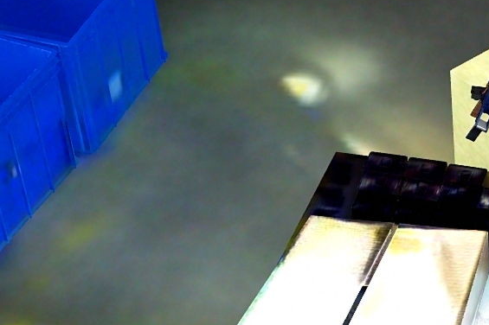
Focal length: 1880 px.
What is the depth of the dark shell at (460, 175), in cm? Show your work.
Physical size ≈ 9.9 cm
Endpoints: (445, 173), (486, 179)
Size in the image = √((486 - 445)² + (179 - 173)²) = 41 px
Distance = focal length · physical size / size in the image = 1880 · 9.9 / 41 = 454.0 cm
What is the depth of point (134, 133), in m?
5.825
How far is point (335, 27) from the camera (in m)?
6.158
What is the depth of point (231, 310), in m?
5.201
